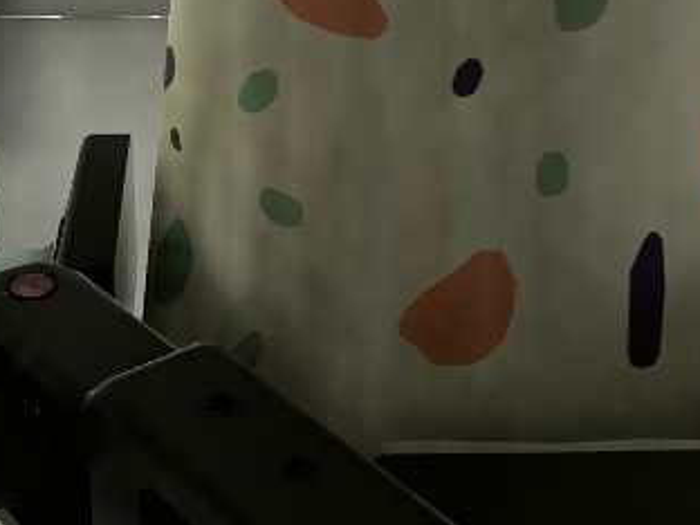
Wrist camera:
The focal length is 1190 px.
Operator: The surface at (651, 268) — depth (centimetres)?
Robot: 11.5
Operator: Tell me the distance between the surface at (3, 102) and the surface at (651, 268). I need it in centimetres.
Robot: 67.7
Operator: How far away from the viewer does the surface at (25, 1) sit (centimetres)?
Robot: 69.3
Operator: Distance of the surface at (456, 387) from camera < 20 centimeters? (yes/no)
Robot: Yes.
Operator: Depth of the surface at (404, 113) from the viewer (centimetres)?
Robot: 11.1
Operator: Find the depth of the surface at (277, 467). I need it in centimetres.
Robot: 8.4
